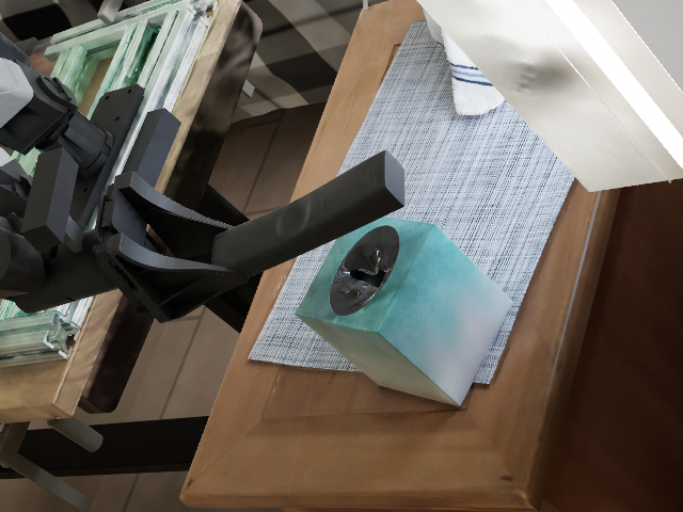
> Find the distance between the teal tissue box located at (402, 309) and the camera. Measure in meters.
About 1.26 meters
> In this image, which is closer: the dark grey bar located at (297, 233) or the point at (361, 76)?
The dark grey bar located at (297, 233)
> Can you tell how far the point at (467, 156) is from the camera (meters)?
About 1.51 meters
> Give me the direct distance from the teal tissue box located at (402, 309) to the dark grey bar located at (297, 233). Measure in meters.
About 0.11 meters
> Camera distance of the point at (407, 207) (meters)?
About 1.52 meters
> Would you say the point at (582, 382) lies more than 3 meters from where the camera is? (Y/N)
N
> Tell me the distance between the point at (582, 382) and the point at (124, 184). Measure in meters.
About 0.45 meters
> Can you tell if the point at (671, 264) is more than 0.65 meters away from the camera? (Y/N)
Y
